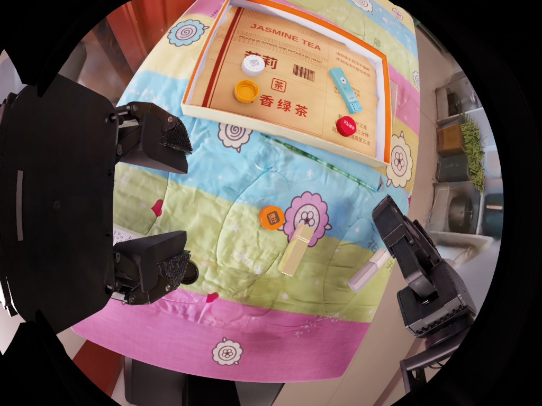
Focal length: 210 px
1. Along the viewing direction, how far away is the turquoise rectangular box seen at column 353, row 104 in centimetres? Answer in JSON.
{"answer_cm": 28.9}
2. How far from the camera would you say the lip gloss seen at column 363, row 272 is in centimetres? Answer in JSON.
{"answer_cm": 30.2}
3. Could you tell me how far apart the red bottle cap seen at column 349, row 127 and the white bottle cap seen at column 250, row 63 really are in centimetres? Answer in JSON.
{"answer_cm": 16.6}
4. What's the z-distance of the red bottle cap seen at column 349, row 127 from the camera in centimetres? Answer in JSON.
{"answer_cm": 28.5}
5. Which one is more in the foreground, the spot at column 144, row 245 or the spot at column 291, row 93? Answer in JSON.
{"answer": "spot at column 144, row 245"}
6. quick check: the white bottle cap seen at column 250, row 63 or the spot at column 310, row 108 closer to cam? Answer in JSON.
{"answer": "white bottle cap seen at column 250, row 63"}
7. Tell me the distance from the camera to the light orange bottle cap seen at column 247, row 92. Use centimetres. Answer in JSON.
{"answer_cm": 25.3}
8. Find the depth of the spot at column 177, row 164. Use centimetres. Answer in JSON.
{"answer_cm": 15.6}
